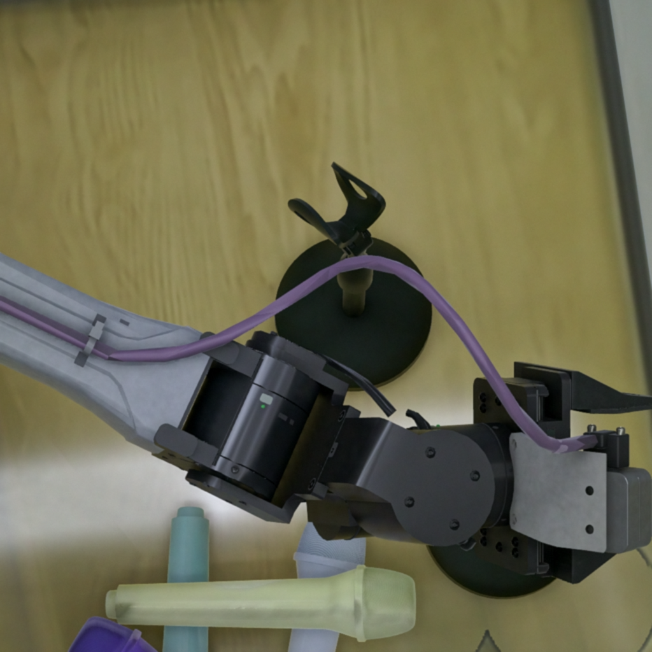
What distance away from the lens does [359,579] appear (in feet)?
4.229

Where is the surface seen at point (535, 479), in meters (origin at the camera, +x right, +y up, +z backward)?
(0.110, -0.080, -1.004)

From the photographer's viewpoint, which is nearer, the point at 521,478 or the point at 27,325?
the point at 27,325

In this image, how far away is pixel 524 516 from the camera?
1013mm

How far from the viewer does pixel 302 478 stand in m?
0.977

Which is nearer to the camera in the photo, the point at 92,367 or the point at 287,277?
the point at 92,367

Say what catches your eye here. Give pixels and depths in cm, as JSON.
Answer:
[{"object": "teal microphone", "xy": [188, 564], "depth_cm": 134.4}, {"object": "cream microphone", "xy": [301, 602], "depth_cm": 129.4}]

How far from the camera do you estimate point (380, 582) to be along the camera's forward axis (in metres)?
1.289

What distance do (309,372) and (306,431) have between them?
34 mm

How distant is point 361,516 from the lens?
0.959 meters

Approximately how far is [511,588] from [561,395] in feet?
1.194

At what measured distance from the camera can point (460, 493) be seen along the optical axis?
0.931 m

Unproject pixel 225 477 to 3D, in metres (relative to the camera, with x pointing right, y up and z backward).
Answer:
(-0.051, -0.076, -0.965)

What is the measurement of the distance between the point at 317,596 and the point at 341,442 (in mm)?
365

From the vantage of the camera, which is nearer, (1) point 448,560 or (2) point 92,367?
(2) point 92,367

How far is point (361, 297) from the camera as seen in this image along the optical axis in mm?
1341

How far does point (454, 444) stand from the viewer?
93.2 cm
